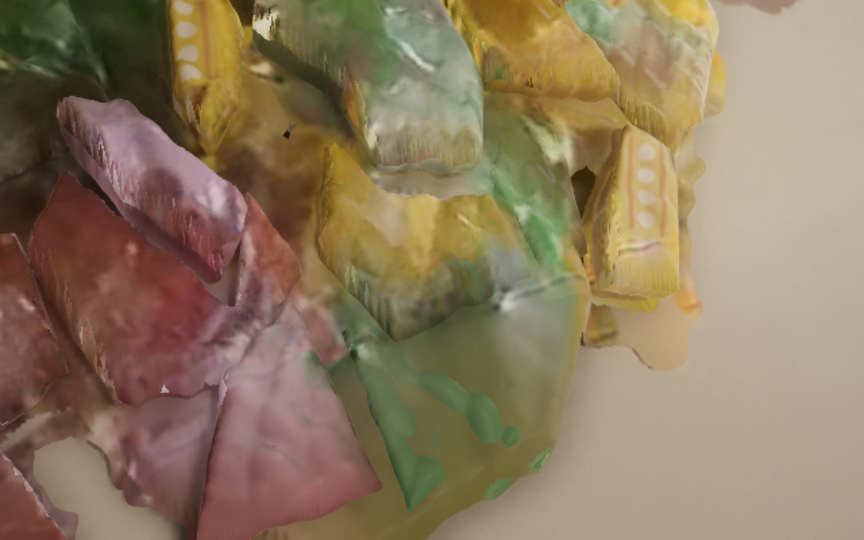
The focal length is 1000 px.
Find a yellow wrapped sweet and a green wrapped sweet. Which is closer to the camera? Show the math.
Yellow wrapped sweet: at (629, 182), depth ≈ 17.8 cm
Green wrapped sweet: at (450, 397), depth ≈ 15.2 cm
Compare the depths: 15.2 < 17.8
Closer: green wrapped sweet
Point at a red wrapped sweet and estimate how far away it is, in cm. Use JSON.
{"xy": [150, 324], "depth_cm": 14.5}
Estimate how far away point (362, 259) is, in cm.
15.5
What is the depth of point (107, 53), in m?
0.167
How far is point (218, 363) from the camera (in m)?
0.145
